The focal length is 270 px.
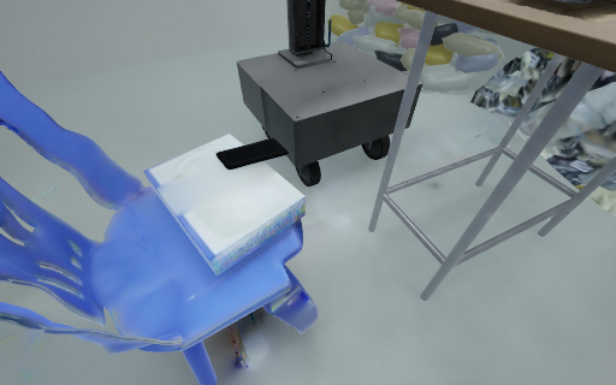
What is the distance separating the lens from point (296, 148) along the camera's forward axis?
0.94 m

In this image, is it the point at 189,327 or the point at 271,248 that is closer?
the point at 189,327

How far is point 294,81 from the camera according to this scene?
1.06 metres

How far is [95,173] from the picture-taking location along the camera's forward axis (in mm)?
542

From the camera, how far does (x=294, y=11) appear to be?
3.380 feet

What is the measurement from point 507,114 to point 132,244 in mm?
1956

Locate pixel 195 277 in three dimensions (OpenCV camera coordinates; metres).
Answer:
(-0.200, 0.150, 0.486)

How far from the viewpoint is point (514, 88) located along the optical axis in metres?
1.61

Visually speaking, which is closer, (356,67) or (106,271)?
(106,271)

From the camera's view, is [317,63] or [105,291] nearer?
[105,291]

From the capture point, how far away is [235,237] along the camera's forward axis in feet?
1.50

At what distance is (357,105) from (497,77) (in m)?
1.23

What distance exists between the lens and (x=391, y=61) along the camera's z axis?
79.45 inches

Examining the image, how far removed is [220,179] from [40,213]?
283mm

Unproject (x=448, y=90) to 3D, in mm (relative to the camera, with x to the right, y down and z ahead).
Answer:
(907, -658, 1773)

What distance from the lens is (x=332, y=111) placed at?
35.71 inches

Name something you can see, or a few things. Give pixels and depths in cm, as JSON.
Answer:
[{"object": "blue plastic chair", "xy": [150, 301], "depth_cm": 45.6}, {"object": "black phone", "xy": [244, 155], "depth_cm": 59.2}, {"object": "white box", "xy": [218, 194], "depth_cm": 52.6}]

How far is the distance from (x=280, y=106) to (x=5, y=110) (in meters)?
0.65
